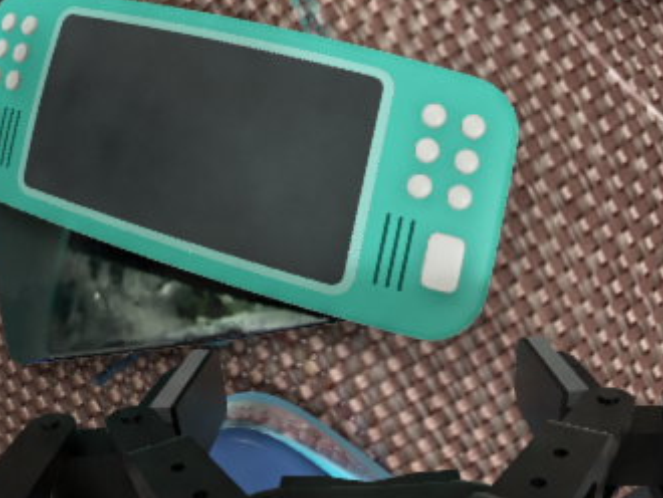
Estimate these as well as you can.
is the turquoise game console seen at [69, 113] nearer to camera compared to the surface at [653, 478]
No
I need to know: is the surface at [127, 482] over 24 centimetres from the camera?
No
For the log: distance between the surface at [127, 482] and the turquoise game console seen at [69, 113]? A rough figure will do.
Around 13 centimetres
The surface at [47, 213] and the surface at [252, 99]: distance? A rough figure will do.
Around 9 centimetres
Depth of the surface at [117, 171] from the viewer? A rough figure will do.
Around 17 centimetres
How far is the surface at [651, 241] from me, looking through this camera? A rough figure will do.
Around 18 centimetres
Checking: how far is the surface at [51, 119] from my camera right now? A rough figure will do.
Around 17 centimetres
